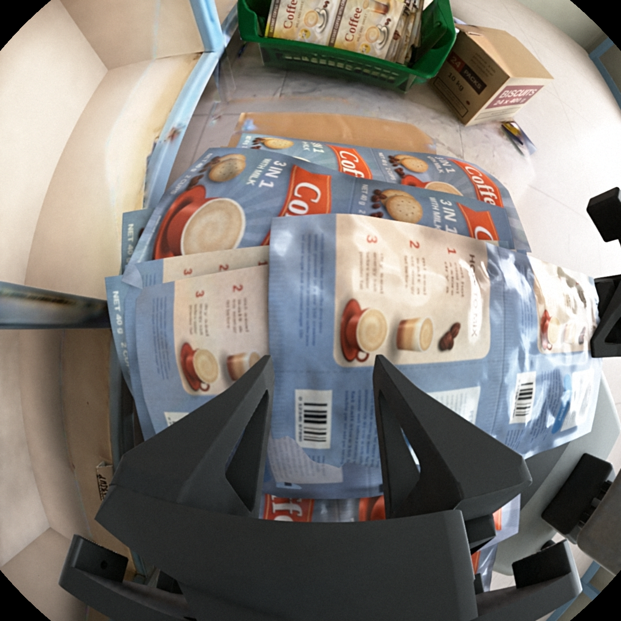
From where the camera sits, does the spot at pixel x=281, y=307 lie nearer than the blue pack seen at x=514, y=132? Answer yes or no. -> Yes
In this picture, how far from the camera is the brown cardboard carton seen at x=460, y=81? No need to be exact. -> 18 inches
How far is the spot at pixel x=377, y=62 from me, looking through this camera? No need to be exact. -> 16 inches
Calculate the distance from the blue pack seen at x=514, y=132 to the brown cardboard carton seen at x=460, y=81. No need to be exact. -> 9 inches
